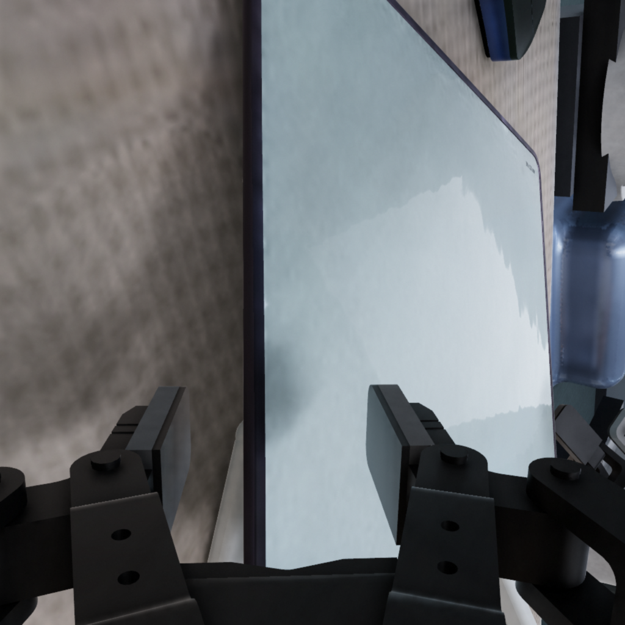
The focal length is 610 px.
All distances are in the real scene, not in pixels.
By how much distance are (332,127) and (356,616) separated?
0.505ft

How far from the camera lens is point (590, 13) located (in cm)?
45.9

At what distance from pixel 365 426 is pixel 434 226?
100 millimetres

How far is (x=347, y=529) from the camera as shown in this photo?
18.4 centimetres

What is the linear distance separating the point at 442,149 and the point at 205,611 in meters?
0.23

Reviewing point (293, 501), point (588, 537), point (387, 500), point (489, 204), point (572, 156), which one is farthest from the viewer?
point (572, 156)

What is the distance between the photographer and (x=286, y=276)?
0.552ft

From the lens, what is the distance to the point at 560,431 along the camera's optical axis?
0.40 meters

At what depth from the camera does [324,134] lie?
190mm

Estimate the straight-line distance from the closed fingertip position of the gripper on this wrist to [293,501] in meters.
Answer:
0.03

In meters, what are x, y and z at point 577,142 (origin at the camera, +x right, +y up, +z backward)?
(0.220, 0.141, -0.505)

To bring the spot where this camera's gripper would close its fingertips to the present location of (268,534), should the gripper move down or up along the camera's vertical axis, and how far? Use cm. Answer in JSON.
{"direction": "down", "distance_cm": 2.7}

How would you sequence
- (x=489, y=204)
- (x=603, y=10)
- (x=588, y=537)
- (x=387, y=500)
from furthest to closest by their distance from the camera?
(x=603, y=10) → (x=489, y=204) → (x=387, y=500) → (x=588, y=537)

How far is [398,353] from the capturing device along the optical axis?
0.724 ft

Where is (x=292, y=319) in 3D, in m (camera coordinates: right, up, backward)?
(-0.006, -0.002, -0.169)

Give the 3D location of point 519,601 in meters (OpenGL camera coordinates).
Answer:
(0.097, -0.135, -0.285)

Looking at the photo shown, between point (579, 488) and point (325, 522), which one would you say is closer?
point (579, 488)

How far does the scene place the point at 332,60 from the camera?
7.77 inches

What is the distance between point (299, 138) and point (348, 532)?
0.389 ft

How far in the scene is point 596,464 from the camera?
408 mm

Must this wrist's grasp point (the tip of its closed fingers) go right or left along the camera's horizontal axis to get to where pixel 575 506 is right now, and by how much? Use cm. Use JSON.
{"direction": "right", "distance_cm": 5.0}

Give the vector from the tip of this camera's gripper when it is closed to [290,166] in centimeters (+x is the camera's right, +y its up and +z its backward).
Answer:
(0.2, 7.0, -2.3)

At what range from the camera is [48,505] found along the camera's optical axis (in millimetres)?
103

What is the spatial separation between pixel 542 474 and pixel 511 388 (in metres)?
0.23

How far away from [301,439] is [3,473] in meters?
0.08

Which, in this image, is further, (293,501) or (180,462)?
(293,501)

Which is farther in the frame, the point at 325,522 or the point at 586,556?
the point at 325,522
